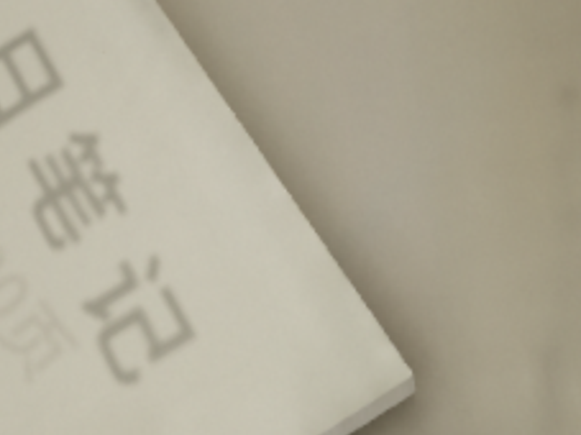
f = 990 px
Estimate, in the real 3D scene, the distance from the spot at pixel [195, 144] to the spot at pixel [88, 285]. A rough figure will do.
around 4 cm
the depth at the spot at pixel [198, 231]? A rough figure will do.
around 22 cm
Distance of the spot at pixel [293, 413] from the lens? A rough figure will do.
around 20 cm
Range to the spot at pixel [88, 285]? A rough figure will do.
around 22 cm
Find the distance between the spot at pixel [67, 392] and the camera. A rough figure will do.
around 21 cm
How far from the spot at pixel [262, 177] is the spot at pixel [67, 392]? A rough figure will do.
around 6 cm
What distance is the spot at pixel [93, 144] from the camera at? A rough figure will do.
around 23 cm
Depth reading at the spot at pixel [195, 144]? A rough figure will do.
around 23 cm
